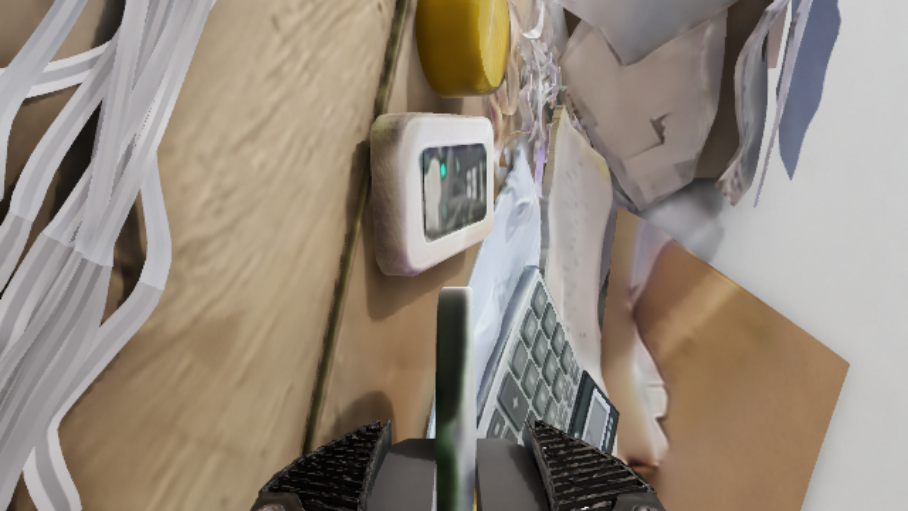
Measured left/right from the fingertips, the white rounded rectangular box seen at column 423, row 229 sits 1.3 centimeters left.
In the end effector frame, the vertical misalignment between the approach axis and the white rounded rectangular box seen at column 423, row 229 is 6.0 centimeters up.
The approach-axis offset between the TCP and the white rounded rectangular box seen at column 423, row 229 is 6.4 centimeters.
